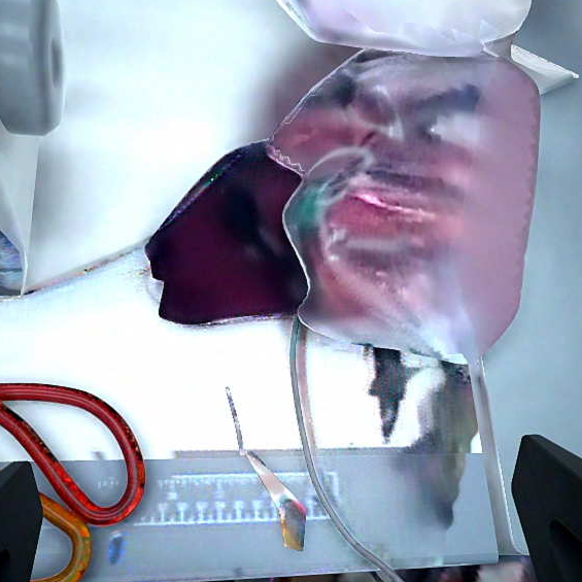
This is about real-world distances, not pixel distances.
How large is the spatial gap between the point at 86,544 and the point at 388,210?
0.228 m

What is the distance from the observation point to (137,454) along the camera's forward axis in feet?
1.058

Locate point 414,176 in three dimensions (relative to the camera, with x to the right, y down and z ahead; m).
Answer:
(0.069, -0.064, 0.341)

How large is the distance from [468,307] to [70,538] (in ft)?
0.805

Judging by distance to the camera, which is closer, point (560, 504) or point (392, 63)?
point (560, 504)

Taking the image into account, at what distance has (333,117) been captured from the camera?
0.355 meters

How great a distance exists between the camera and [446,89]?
1.172 feet

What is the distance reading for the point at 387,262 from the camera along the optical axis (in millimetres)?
327

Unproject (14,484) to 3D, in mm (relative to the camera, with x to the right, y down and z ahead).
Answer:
(-46, 33, 102)

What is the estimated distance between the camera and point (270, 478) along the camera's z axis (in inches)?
13.26

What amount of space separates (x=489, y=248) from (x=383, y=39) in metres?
0.133

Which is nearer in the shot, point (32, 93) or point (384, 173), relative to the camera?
point (32, 93)

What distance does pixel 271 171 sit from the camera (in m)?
0.350

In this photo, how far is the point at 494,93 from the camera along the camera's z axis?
374 millimetres

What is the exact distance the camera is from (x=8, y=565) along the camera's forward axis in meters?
0.100

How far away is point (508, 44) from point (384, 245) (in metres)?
0.161

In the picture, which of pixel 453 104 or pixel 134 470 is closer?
pixel 134 470
